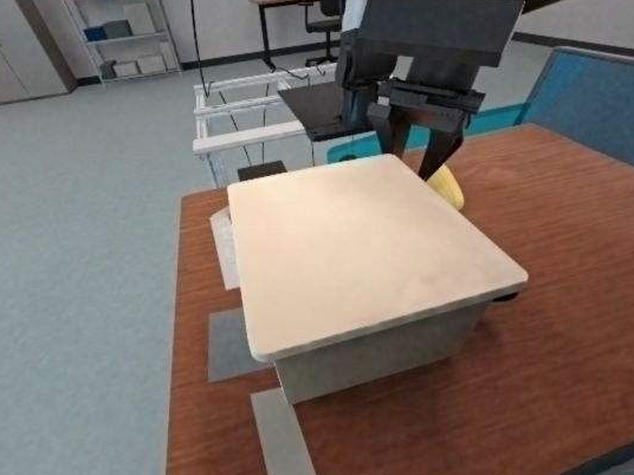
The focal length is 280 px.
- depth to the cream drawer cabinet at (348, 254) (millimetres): 171
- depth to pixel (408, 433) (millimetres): 194
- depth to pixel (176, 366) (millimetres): 224
